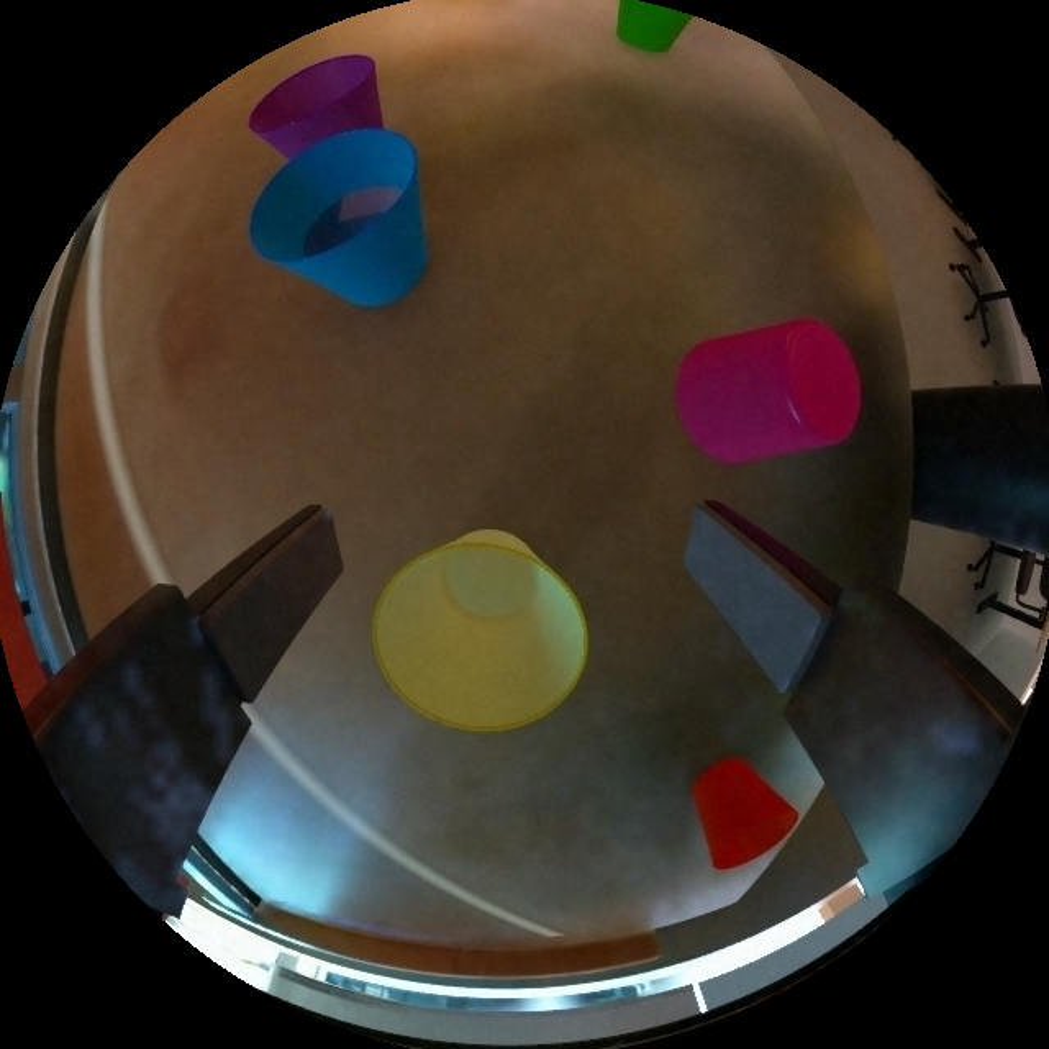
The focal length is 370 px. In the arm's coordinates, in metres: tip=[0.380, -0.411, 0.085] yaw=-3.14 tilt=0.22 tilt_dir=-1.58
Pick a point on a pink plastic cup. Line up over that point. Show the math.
Pink plastic cup: pixel (774, 390)
Going straight down, the gripper lands at: (511, 493)
Offset right in the picture ≈ 0.106 m
Offset up in the picture ≈ 0.050 m
Picture right, in the arm's axes = (cos(yaw), sin(yaw)) = (cos(-3.14), sin(-3.14)) = (-1.000, -0.002)
Picture up, in the arm's axes = (-sin(yaw), cos(yaw)) = (0.002, -1.000)
Move = offset right × picture right + offset up × picture up = 0.106 × (-1.000, -0.002) + 0.050 × (0.002, -1.000) = (-0.106, -0.050) m
Target = tip + move = (0.380, -0.411) + (-0.106, -0.050) = (0.274, -0.461) m
Length of the move = √((-0.106)² + (-0.050)²) = 0.117 m
Lined up already (within 0.02 m)? 0.117 ≥ 0.02, so no
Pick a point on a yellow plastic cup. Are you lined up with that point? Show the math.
Yellow plastic cup: pixel (505, 653)
Going straight down, the gripper lands at: (511, 493)
Offset right in the picture ≈ -0.005 m
Offset up in the picture ≈ -0.079 m
Picture right, in the arm's axes = (cos(yaw), sin(yaw)) = (cos(-3.14), sin(-3.14)) = (-1.000, -0.002)
Picture up, in the arm's axes = (-sin(yaw), cos(yaw)) = (0.002, -1.000)
Move = offset right × picture right + offset up × picture up = -0.005 × (-1.000, -0.002) + (-0.079) × (0.002, -1.000) = (0.005, 0.079) m
Target = tip + move = (0.380, -0.411) + (0.005, 0.079) = (0.385, -0.332) m
Length of the move = √(0.005² + 0.079²) = 0.079 m
Lined up (within 0.02 m)? 0.079 ≥ 0.02, so no
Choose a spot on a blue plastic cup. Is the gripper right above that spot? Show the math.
Blue plastic cup: pixel (346, 220)
Going straight down, the gripper lands at: (511, 493)
Offset right in the picture ≈ -0.086 m
Offset up in the picture ≈ 0.150 m
Picture right, in the arm's axes = (cos(yaw), sin(yaw)) = (cos(-3.14), sin(-3.14)) = (-1.000, -0.002)
Picture up, in the arm's axes = (-sin(yaw), cos(yaw)) = (0.002, -1.000)
Move = offset right × picture right + offset up × picture up = -0.086 × (-1.000, -0.002) + 0.150 × (0.002, -1.000) = (0.086, -0.150) m
Target = tip + move = (0.380, -0.411) + (0.086, -0.150) = (0.466, -0.561) m
Length of the move = √(0.086² + (-0.150)²) = 0.173 m
Lined up (within 0.02 m)? 0.173 ≥ 0.02, so no
